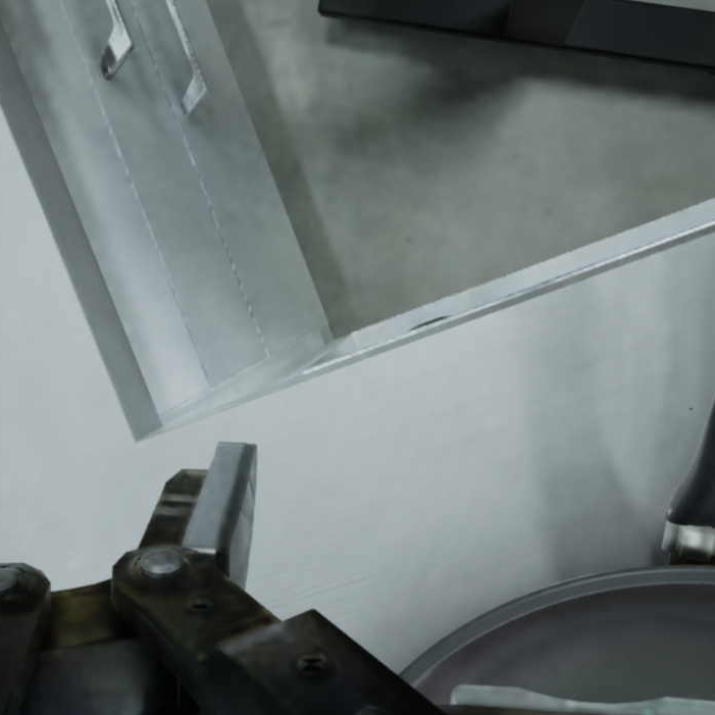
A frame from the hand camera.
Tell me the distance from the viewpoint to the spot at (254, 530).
41.6cm.
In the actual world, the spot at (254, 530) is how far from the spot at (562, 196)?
97.6cm.
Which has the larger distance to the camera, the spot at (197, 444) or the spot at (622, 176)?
The spot at (622, 176).
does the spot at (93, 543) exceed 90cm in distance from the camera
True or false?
False.
